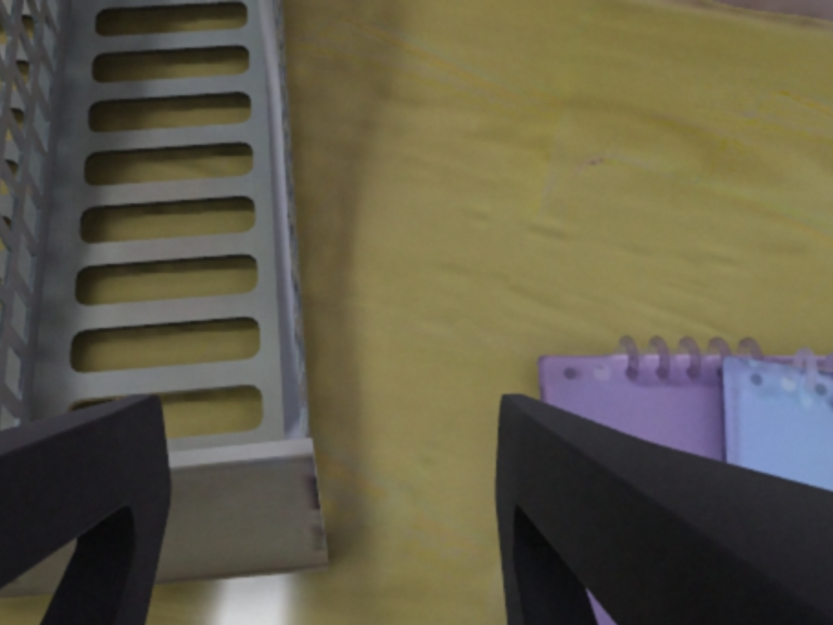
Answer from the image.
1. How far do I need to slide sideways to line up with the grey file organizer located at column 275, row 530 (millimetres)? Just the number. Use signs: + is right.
-21
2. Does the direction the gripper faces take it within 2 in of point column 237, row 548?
Nope
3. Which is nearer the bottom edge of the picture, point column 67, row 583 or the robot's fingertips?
Point column 67, row 583
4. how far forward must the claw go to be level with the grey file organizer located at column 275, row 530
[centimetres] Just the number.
8.1
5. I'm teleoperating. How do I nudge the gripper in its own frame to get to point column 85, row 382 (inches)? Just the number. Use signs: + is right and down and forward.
(-3.3, 2.6, 5.6)
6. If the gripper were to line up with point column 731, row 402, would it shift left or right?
right
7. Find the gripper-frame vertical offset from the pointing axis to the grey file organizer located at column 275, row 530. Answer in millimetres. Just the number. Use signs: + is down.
73
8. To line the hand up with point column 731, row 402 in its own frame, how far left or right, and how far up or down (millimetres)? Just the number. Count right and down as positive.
(107, 69)
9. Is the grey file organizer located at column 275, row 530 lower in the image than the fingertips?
Yep
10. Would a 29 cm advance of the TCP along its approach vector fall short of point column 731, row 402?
Nope
